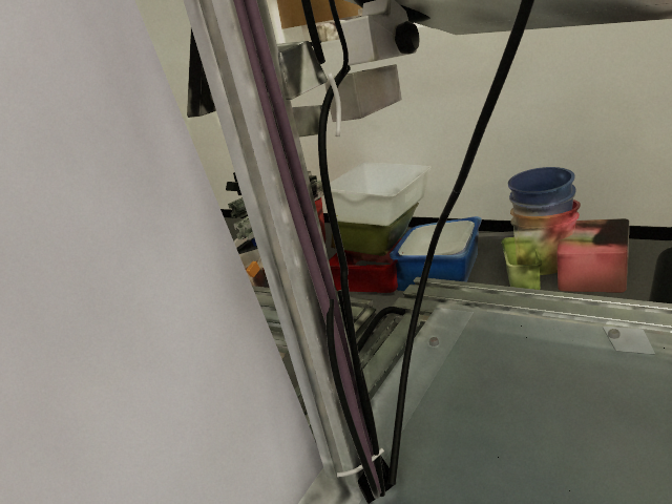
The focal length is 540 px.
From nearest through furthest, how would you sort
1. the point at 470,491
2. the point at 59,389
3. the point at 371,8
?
the point at 59,389 → the point at 470,491 → the point at 371,8

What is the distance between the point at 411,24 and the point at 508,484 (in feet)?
1.10

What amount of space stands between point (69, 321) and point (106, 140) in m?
0.09

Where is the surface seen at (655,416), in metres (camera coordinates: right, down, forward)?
(0.240, 0.123, 0.407)

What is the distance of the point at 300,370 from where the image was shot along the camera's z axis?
14.52 inches

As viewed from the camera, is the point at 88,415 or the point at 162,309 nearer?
the point at 88,415

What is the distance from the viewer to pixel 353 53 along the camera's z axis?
15.24 inches

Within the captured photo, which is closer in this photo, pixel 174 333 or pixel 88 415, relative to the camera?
pixel 88 415

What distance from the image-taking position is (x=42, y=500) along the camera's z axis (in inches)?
9.72

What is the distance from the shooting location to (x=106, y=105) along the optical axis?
26.4 cm

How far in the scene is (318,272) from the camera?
32.5 cm

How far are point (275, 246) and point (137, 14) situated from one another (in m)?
0.14

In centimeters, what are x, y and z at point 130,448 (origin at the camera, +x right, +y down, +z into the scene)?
(-10.8, 10.4, 28.6)

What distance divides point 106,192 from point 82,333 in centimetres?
6.9

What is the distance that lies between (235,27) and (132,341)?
6.59 inches

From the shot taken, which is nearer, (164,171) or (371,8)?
(164,171)

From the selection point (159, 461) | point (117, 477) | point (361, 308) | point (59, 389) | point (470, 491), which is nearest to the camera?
point (59, 389)

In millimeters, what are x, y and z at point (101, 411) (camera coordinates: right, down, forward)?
(-117, 79, 270)

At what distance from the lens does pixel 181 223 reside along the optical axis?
0.31 m

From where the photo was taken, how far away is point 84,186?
0.842 ft

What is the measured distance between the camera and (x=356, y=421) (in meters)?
0.36

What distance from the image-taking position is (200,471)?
1.077 feet

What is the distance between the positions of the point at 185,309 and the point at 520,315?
0.38 meters
